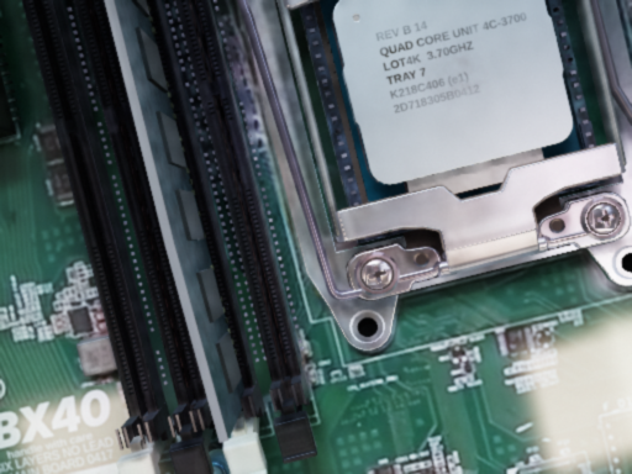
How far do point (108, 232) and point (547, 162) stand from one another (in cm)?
9.0

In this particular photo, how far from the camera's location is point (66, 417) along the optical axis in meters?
0.133

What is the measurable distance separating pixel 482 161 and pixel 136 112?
6.7 centimetres

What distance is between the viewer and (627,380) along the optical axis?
131 millimetres

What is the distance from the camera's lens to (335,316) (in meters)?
0.129

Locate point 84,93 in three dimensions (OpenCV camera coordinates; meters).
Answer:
(-0.049, -0.030, 0.130)

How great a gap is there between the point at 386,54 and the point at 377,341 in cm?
5.9

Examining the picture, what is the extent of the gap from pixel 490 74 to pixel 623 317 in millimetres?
59

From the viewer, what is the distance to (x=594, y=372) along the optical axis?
131mm

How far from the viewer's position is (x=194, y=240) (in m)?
0.114

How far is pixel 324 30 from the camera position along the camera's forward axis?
128 mm

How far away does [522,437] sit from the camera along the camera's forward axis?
13.1 centimetres

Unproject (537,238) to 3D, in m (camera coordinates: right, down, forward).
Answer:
(0.045, 0.000, 0.124)

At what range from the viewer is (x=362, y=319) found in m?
0.130
